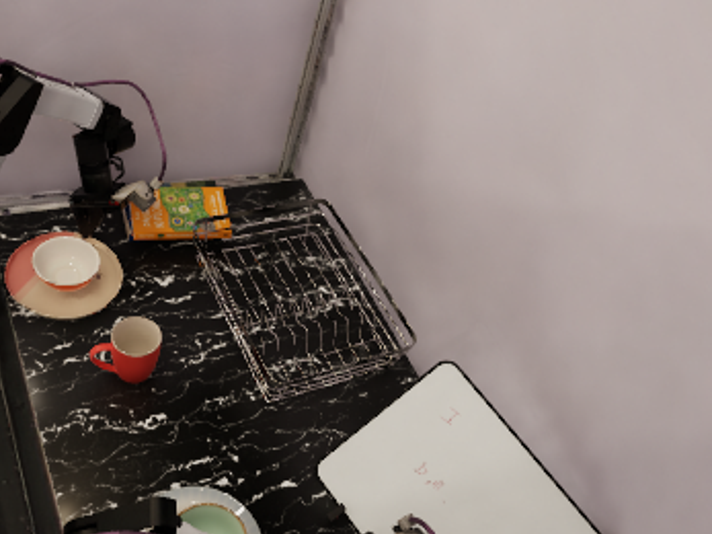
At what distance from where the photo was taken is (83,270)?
1337 millimetres

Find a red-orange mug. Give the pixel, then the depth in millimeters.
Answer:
(132,333), 1224 millimeters

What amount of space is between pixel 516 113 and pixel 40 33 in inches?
32.58

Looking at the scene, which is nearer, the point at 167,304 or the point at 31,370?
the point at 31,370

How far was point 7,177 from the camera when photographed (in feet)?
4.699

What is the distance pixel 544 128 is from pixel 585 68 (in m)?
0.105

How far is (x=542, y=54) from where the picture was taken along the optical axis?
40.97 inches

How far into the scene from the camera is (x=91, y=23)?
50.20 inches

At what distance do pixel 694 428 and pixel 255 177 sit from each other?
3.712ft

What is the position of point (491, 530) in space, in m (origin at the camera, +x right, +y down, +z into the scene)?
(0.210, 0.412, 1.094)

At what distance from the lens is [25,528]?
3.316 feet

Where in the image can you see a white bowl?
(58, 255)

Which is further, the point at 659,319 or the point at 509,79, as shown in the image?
the point at 509,79

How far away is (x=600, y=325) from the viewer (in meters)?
1.029

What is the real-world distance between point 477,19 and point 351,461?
73.0 cm

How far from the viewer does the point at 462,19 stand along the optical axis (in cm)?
117.0

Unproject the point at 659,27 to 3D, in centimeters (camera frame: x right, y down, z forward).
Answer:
(35.9, -28.2, 88.1)

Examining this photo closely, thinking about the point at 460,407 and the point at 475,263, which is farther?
the point at 475,263

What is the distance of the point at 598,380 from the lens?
1048 millimetres
